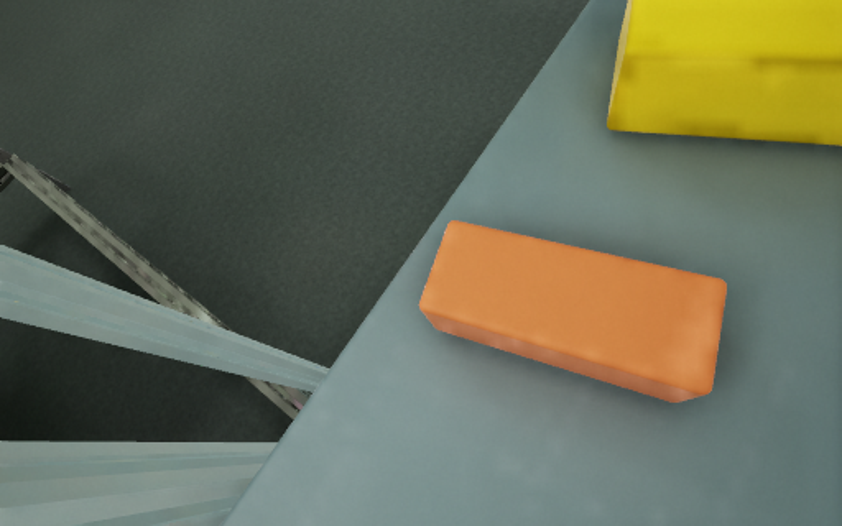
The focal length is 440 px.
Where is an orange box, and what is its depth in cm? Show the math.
Pixel: (614, 329)
Endpoints: (427, 280), (718, 345)
Size in pixels = sqrt((718 - 427)^2 + (345 - 280)^2) = 298 px
Actual size: about 9.8 cm
Depth = focal length * actual size / size in pixels = 440 * 9.8 / 298 = 14.5 cm
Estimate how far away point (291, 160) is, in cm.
111.9
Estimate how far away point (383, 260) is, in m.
0.95
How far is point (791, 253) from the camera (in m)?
0.18
